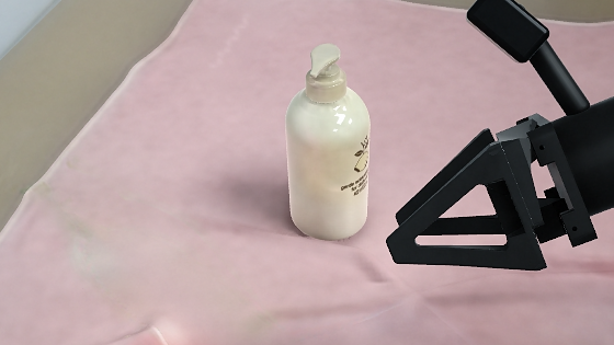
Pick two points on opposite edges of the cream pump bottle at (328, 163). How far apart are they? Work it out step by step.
Real size ≈ 6.8 cm
Edge pixels: (287, 163), (368, 163)
Size in the image = 368 - 287 = 81 px
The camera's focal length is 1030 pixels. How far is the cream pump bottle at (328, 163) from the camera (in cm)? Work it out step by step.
Depth = focal length · real size / size in the image = 1030 · 6.8 / 81 = 86.5 cm
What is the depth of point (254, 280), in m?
0.870
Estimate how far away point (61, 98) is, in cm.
109.9
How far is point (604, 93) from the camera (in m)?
1.031
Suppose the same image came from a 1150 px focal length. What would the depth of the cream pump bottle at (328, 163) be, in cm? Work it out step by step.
Depth = focal length · real size / size in the image = 1150 · 6.8 / 81 = 96.5 cm
